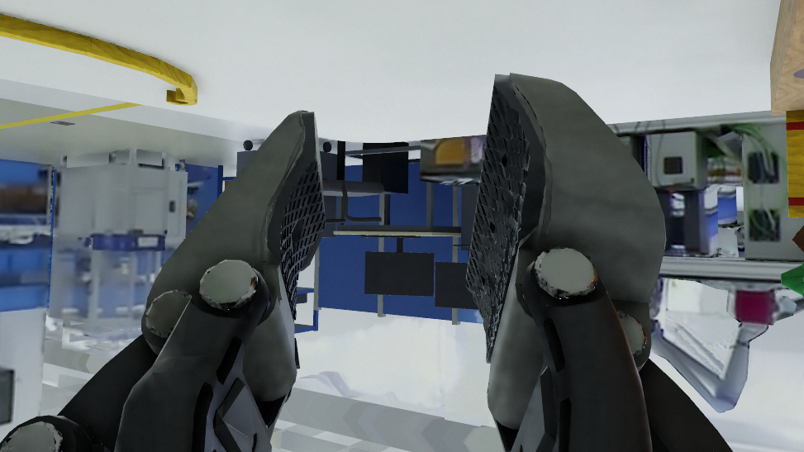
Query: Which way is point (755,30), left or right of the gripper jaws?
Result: Right
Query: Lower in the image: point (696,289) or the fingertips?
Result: Point (696,289)
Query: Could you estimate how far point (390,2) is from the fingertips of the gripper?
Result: About 5 in
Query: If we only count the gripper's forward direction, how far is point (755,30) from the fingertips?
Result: About 6 in
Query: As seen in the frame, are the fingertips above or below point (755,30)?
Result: Below
